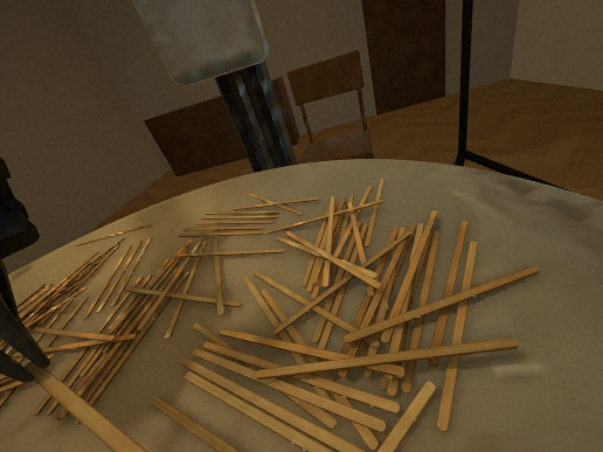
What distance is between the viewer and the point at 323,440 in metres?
0.122

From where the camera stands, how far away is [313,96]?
1.403 metres

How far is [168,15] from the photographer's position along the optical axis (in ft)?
1.309

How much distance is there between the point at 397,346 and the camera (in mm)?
139

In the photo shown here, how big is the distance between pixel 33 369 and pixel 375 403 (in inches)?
6.51

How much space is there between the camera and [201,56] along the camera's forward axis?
42.5 cm

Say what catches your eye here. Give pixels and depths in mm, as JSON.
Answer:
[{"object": "chair", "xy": [337, 77], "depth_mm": 1330}]

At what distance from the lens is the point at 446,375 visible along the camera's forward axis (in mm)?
126

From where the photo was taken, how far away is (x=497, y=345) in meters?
0.114

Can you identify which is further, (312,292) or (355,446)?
(312,292)

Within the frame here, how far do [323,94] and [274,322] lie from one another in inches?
56.47

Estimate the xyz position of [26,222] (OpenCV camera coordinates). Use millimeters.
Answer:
(-164, -2, 168)

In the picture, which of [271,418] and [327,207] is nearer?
[271,418]

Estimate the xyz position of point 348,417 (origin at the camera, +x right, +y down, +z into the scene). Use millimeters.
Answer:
(23, 91, 124)

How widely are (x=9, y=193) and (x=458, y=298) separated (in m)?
0.275

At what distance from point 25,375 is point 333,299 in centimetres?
15.9

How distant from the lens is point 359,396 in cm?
13.0

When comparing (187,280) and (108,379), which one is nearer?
(108,379)
